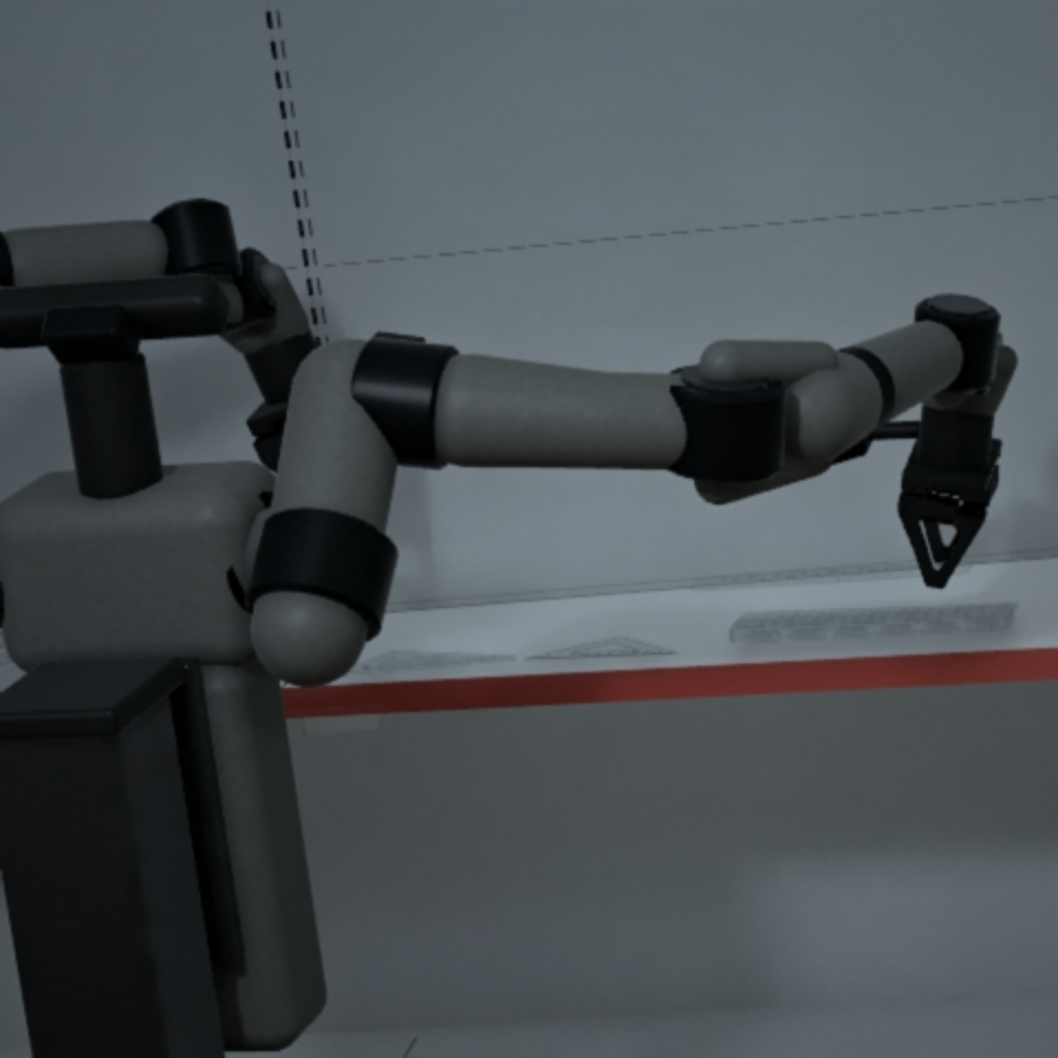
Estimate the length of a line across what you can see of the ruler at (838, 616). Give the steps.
True size ≈ 22.4 cm
Edge pixels: (736, 620), (1015, 610)
Size in pixels = √((1015 - 736)² + (620 - 610)²) = 279 px
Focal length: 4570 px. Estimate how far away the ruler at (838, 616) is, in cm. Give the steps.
Distance from the camera = focal length × true size / size in pixels = 4570 × 22.4 / 279 = 366.9 cm
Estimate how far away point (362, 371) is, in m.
3.176
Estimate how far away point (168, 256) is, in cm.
351.8
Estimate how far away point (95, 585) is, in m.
3.181
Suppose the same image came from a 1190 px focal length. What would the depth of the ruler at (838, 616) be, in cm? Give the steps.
Distance from the camera = focal length × true size / size in pixels = 1190 × 22.4 / 279 = 95.5 cm
